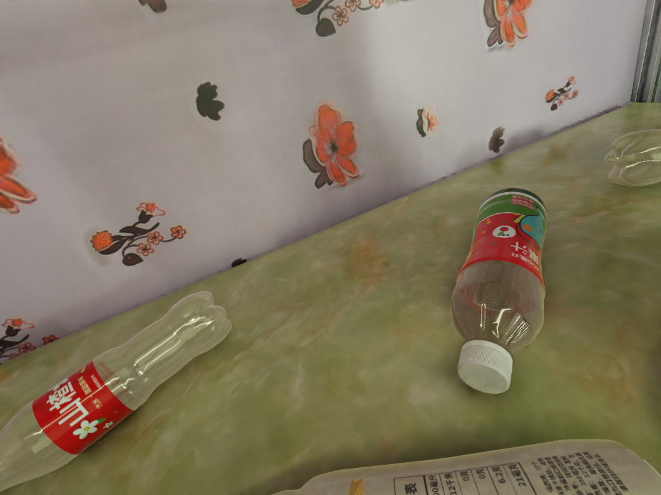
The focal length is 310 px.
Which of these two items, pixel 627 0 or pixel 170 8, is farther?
pixel 627 0

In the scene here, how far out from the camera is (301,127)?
442 mm

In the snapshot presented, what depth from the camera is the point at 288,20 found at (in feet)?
1.270

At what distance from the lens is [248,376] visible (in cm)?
28.8

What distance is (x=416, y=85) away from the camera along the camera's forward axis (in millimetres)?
465

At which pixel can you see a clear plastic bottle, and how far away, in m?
(62, 434), 0.243 m

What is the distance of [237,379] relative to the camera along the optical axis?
0.289 metres

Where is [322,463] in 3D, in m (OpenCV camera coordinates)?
(-0.005, 0.143, 0.208)

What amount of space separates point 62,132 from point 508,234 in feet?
1.598

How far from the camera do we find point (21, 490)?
0.257 m

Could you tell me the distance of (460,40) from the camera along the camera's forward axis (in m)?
0.458

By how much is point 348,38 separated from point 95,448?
525mm

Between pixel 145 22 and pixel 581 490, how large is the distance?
1.663 ft

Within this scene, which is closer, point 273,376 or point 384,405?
point 384,405

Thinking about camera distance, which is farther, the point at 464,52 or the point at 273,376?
the point at 464,52

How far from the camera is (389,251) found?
0.393 meters

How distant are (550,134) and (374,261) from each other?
45.2 cm

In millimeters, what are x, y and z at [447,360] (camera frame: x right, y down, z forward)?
(91, 88, 244)
